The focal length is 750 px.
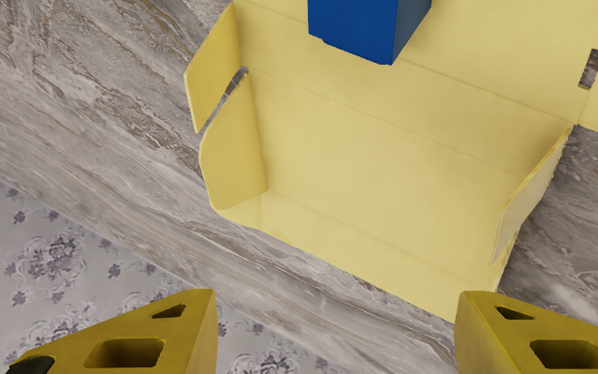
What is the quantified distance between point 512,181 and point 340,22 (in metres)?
0.11

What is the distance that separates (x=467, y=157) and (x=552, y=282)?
8.8 cm

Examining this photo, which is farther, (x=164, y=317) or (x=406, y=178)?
(x=406, y=178)

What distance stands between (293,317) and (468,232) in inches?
9.70

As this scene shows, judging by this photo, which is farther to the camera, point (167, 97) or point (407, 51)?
point (167, 97)

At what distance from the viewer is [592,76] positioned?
9.85 inches

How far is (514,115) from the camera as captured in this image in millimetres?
280

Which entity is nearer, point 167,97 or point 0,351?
point 167,97

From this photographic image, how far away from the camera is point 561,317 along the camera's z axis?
12.3cm

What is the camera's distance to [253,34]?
1.066ft

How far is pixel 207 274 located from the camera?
0.60 metres

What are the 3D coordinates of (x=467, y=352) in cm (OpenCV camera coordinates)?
(3.0, 2.9, 13.3)

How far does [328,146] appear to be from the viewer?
14.18 inches

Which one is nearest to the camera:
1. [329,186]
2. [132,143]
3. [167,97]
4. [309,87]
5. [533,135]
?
[533,135]

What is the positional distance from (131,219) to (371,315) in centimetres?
21.8

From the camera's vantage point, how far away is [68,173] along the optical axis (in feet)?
1.95

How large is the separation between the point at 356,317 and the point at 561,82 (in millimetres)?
287

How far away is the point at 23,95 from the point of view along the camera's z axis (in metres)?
0.52

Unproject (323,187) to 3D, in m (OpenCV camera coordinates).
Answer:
(0.013, 0.000, 0.394)

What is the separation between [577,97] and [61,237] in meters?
0.56

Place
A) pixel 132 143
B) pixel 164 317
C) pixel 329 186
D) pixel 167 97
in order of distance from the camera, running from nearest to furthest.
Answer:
pixel 164 317 < pixel 329 186 < pixel 167 97 < pixel 132 143

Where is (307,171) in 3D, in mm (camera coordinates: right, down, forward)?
(4, -8, 389)

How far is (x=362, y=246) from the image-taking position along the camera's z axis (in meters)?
0.42
